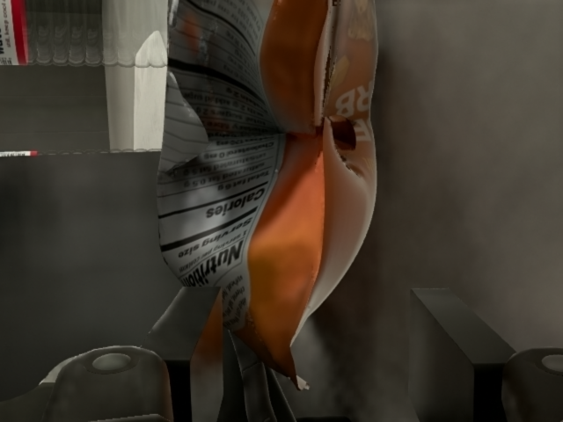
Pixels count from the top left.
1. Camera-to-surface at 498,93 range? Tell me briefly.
Roughly 4.8 inches from the viewpoint.
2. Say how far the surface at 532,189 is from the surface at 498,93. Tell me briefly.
It comes to 0.8 inches.
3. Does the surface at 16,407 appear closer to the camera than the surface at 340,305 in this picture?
Yes.
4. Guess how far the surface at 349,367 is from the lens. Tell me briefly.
Roughly 7.7 inches.
